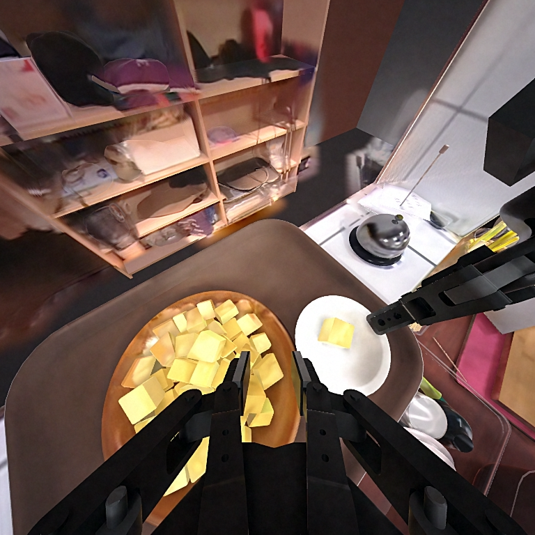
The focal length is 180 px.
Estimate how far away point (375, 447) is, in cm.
8.6
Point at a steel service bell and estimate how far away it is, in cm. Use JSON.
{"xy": [382, 244], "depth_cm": 27.4}
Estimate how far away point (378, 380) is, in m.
0.165
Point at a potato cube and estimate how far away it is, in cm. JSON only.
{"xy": [142, 397], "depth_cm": 15.6}
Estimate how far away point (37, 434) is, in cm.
17.4
